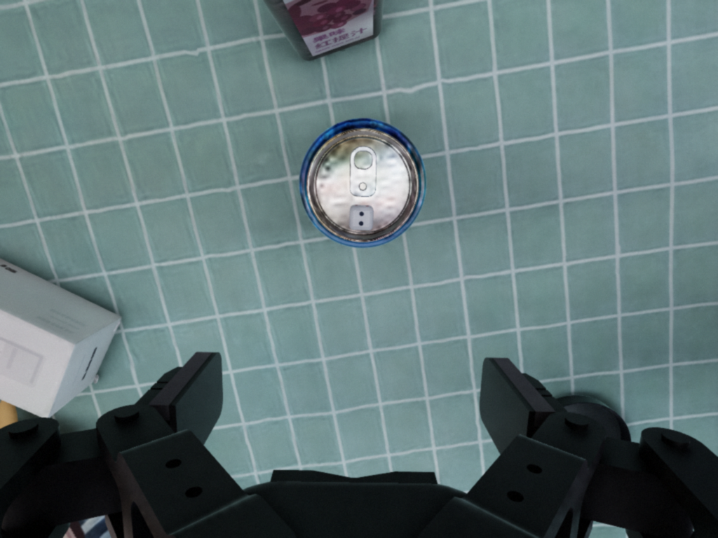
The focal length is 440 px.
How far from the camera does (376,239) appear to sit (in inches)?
8.48

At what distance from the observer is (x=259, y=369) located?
1.155 feet

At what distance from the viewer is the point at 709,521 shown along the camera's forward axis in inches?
2.89

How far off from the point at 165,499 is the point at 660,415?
409mm

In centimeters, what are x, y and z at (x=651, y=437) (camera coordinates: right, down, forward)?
(6.3, 3.7, 9.5)

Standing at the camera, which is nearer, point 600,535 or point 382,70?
point 382,70

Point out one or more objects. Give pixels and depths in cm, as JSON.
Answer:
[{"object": "small white die", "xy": [360, 214], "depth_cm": 20.6}]

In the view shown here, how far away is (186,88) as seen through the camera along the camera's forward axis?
0.306m

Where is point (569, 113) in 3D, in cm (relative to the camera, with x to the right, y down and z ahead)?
(14.8, -10.9, 30.8)

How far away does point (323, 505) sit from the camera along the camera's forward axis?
2.91 inches

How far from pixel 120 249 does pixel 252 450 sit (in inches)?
7.61

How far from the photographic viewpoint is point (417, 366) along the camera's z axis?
35.1 centimetres

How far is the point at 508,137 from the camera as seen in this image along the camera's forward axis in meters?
0.312

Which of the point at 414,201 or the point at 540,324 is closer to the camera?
the point at 414,201

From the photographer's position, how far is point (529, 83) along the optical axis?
0.304 m

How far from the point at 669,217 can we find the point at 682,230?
0.048 ft

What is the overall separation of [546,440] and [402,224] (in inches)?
5.31

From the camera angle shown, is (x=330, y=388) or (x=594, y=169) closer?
(x=594, y=169)
